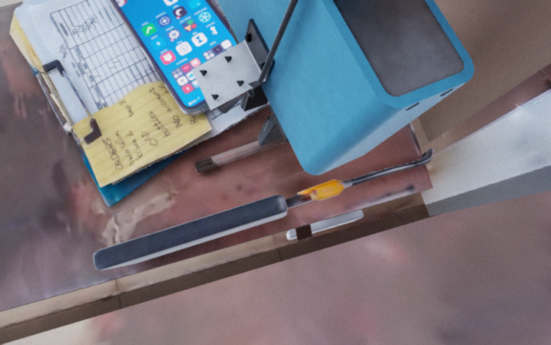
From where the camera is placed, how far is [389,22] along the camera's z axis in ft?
0.41

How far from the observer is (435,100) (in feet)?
0.43

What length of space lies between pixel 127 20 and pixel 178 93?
9.5 cm

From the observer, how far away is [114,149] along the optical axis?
296 millimetres

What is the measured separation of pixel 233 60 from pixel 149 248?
0.13m

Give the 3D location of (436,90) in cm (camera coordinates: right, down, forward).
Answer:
(5.7, -2.9, 11.9)

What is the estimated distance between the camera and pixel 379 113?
11.8 centimetres

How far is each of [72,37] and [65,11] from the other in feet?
0.10

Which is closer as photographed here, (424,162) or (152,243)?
(152,243)

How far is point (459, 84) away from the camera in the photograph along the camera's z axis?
12.3 cm

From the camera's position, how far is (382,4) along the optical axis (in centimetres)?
12.5

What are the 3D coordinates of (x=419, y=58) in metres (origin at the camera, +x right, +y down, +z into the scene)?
(0.052, -0.041, 0.122)

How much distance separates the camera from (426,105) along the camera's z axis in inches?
5.22

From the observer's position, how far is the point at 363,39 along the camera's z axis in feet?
0.39

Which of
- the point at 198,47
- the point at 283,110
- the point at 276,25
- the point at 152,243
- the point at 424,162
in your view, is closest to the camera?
the point at 276,25

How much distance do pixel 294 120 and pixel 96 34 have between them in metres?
0.27

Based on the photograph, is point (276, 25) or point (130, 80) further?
point (130, 80)
